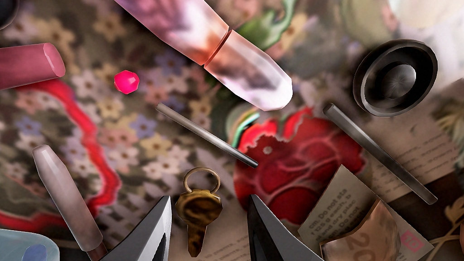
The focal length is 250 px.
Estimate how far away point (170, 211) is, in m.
0.11
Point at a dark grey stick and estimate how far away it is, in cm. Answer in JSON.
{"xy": [345, 127], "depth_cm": 9.2}
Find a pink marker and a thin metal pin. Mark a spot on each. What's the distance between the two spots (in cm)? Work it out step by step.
Pink marker: at (12, 60), depth ≈ 6.9 cm
Thin metal pin: at (162, 110), depth ≈ 8.4 cm
Difference in the image plane ≈ 4.0 cm
Depth difference = 8.4 - 6.9 = 1.5 cm
Distance = √(difference in the image plane² + depth difference²) = √(4.0² + 1.5²) = 4.3 cm
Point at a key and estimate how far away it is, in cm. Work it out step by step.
Position in the image: (193, 204)
Edges: (175, 204), (217, 218)
Size in the image = √((217 - 175)² + (218 - 204)²) = 44 px
True size ≈ 2.0 cm
Depth = focal length × true size / size in the image = 250 × 2.0 / 44 = 11.4 cm
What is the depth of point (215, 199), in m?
0.11
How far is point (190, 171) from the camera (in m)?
0.10
